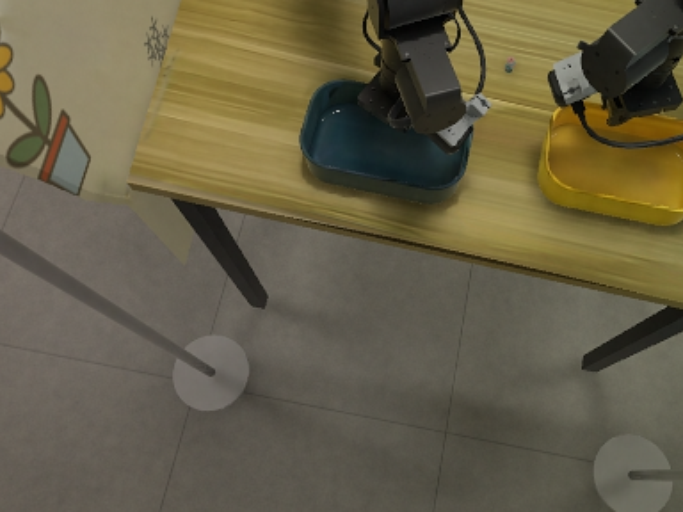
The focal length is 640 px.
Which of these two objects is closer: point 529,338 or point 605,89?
point 605,89

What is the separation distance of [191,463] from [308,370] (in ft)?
1.10

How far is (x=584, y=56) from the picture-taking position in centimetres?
60.4

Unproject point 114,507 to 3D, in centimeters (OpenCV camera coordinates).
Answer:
(-50.4, 56.2, 145.7)

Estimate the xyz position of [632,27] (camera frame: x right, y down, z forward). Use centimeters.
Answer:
(26.4, -20.7, 55.9)

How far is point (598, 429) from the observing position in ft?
4.75

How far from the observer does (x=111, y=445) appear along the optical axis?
150.2 cm

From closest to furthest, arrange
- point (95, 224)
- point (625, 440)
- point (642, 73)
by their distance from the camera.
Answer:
1. point (642, 73)
2. point (625, 440)
3. point (95, 224)

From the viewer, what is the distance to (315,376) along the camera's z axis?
1.53 metres

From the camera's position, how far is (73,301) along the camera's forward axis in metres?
1.62

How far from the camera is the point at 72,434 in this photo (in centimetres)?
151.5

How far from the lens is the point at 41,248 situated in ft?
5.49

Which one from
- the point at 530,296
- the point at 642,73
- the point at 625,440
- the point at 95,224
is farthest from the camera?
the point at 95,224

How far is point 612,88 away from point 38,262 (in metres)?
0.65

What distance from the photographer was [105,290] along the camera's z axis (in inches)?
64.03

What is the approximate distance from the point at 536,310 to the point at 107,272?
1.08m

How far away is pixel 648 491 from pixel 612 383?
0.25 meters

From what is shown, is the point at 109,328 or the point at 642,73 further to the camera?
the point at 109,328

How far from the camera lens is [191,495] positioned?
4.777 ft

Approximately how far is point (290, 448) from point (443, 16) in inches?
44.00

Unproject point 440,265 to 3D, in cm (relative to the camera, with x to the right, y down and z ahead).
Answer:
(25.1, 2.5, 160.0)

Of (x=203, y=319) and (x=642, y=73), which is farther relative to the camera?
(x=203, y=319)

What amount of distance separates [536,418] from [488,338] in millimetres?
216
